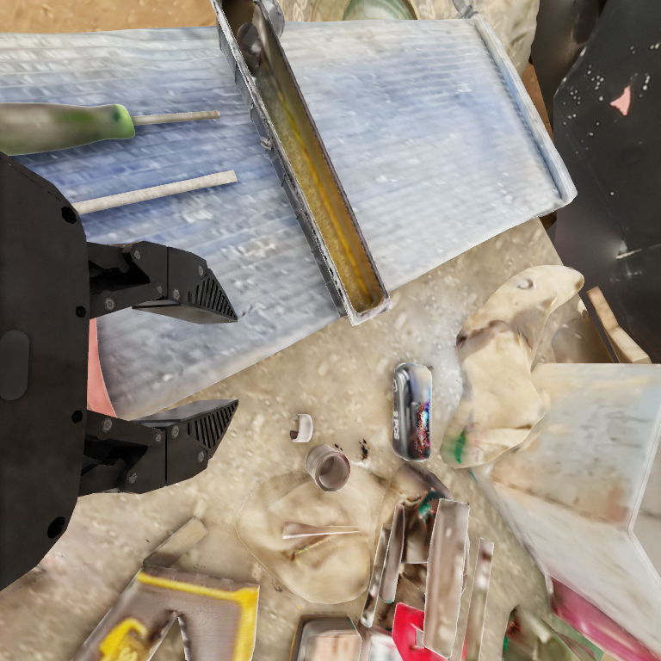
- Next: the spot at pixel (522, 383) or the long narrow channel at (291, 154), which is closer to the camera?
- the long narrow channel at (291, 154)
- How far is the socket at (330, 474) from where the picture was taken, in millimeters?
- about 298 mm
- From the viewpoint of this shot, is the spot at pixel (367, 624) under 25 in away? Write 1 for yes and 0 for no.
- 1
